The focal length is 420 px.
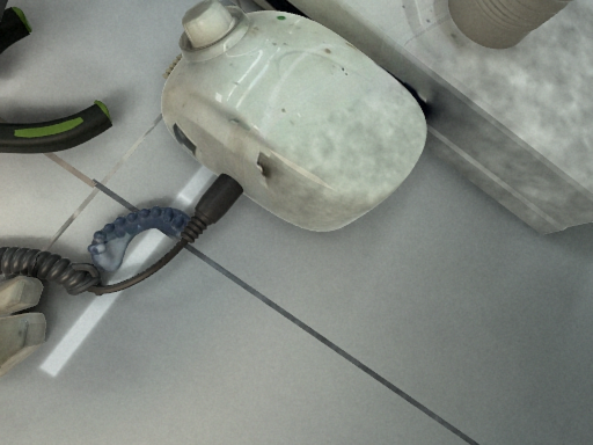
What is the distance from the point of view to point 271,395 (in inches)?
9.59

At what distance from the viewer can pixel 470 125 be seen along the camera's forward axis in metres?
0.26

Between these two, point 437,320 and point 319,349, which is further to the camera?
point 437,320

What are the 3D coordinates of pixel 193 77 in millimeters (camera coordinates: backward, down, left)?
(-224, -78, 55)

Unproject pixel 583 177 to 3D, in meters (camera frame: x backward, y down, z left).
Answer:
(-0.256, -0.027, -0.177)

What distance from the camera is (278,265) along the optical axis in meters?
0.26

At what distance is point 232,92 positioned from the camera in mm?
212

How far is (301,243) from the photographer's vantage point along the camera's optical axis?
26.8 cm

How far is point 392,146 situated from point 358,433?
0.17 meters

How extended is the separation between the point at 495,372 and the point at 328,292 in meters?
0.13

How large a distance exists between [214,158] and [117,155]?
6.5 cm

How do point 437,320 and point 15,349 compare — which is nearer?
point 15,349

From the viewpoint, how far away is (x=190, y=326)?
0.24 meters

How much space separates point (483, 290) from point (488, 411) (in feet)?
0.26

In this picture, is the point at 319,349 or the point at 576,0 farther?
the point at 576,0

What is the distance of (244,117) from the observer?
0.689 feet

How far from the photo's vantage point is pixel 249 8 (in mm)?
280
